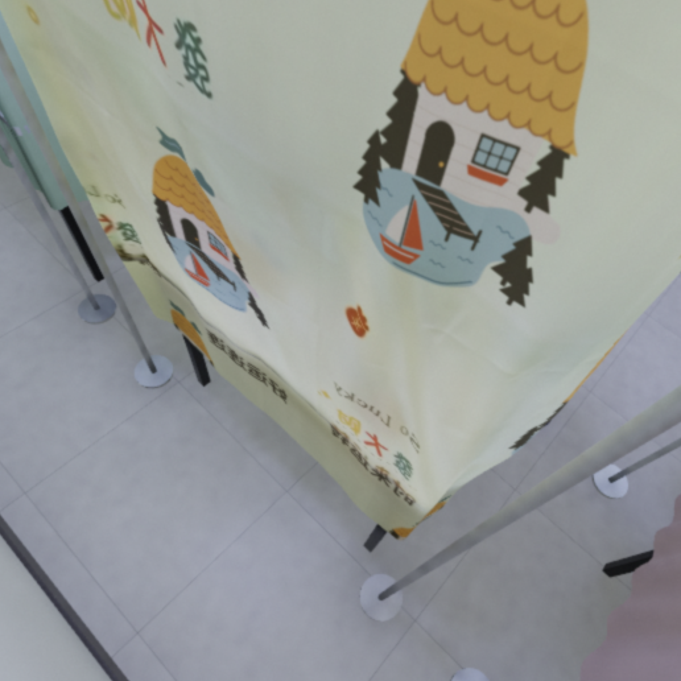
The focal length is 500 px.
Which has the larger depth value, point (108, 304) or point (610, 660)?
A: point (610, 660) B: point (108, 304)
Answer: B: point (108, 304)
Compared with point (11, 543), is point (1, 48) closer to the camera?
A: No B: Yes
Answer: B: Yes
I'd like the distance from the camera to point (144, 382).
A: 6.3 feet B: 11.5 feet
Answer: A: 6.3 feet
Estimate how far point (11, 543) lies from point (144, 382) in the physical scene.
A: 1.1 feet B: 4.0 feet C: 2.1 feet
Answer: C: 2.1 feet
